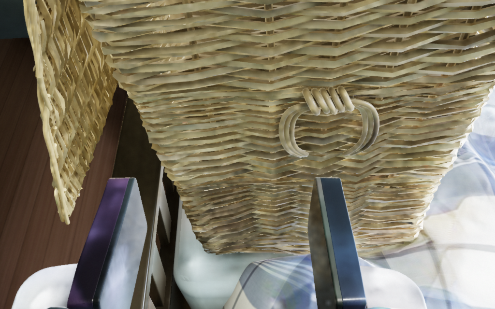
fingertips—the spot at (x=249, y=170) distance? Use a full sentence. -> The gap between the jaw tips and the spot at (x=249, y=170) is about 14.3 inches.
Relative to where the hand is now, is the spot at (x=272, y=151) left or right? Use a full sentence. -> Horizontally, the spot at (x=272, y=151) is offset from the gripper to the right.
How far does the hand have to reach forward to get level with the spot at (x=267, y=122)? Use a full sentence. -> Moving straight along its axis, the tool tip reaches the level of the spot at (x=267, y=122) after 9.3 inches.
